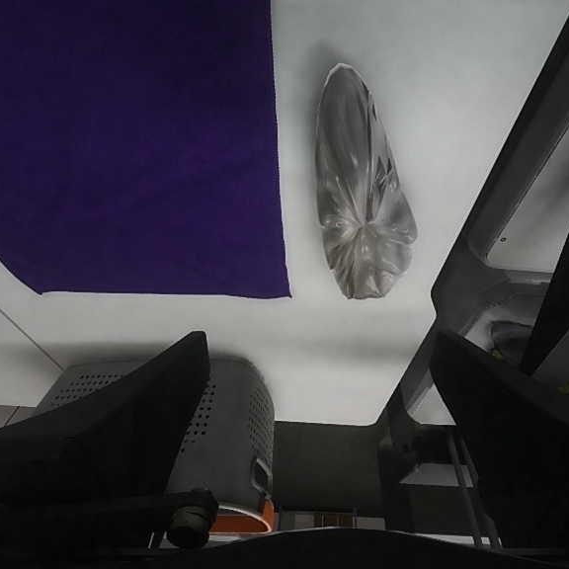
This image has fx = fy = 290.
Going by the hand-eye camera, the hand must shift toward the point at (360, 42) up.
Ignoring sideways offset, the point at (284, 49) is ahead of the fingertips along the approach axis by 5 inches.
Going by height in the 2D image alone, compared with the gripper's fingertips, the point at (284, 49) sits higher.
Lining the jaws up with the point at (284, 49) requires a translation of 1 inch left and 6 inches up.
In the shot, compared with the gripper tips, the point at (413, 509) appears lower.
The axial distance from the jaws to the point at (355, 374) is 12 inches.
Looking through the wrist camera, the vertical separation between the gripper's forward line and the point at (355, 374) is 10 inches down.
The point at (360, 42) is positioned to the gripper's right.
